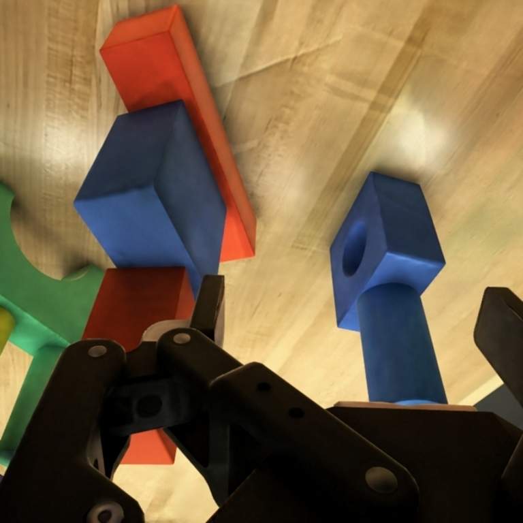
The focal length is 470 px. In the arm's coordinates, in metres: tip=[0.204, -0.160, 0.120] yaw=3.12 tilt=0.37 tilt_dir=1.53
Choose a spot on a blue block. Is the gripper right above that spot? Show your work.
Blue block: pixel (148, 223)
Spot straight below the gripper: (319, 95)
Gap right in the picture ≈ -0.079 m
Gap up in the picture ≈ -0.007 m
Picture right, in the arm's axes = (cos(yaw), sin(yaw)) = (cos(3.12), sin(3.12)) = (-1.000, 0.022)
Picture up, in the arm's axes = (-sin(yaw), cos(yaw)) = (-0.022, -1.000)
Move = gap right * picture right + gap up * picture up = -0.079 * (-1.000, 0.022) + (-0.007) * (-0.022, -1.000) = (0.079, 0.005) m
New position = tip + move = (0.204, -0.160) + (0.079, 0.005) = (0.283, -0.155) m
Length of the move = sqrt(0.079^2 + 0.005^2) = 0.079 m
Lined up (within 0.02 m)? 0.079 >= 0.02, so no
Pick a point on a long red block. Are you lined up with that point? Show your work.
Long red block: pixel (136, 59)
Spot straight below the gripper: (319, 95)
Gap right in the picture ≈ -0.095 m
Gap up in the picture ≈ 0.031 m
Picture right, in the arm's axes = (cos(yaw), sin(yaw)) = (cos(3.12), sin(3.12)) = (-1.000, 0.022)
Picture up, in the arm's axes = (-sin(yaw), cos(yaw)) = (-0.022, -1.000)
Move = gap right * picture right + gap up * picture up = -0.095 * (-1.000, 0.022) + 0.031 * (-0.022, -1.000) = (0.094, -0.033) m
New position = tip + move = (0.204, -0.160) + (0.094, -0.033) = (0.298, -0.193) m
Length of the move = sqrt(0.094^2 + (-0.033)^2) = 0.100 m
Lined up (within 0.02 m)? 0.100 >= 0.02, so no
